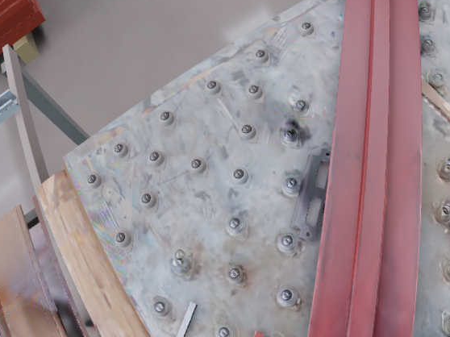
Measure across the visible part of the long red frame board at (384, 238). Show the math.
Actual span ≈ 13.0 cm
Endpoints: (321, 230), (419, 243)
Span in pixels = √((419 - 321)² + (243 - 230)²) = 99 px
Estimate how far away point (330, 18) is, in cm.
77.1
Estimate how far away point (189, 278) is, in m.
0.583
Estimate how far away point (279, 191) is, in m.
0.629
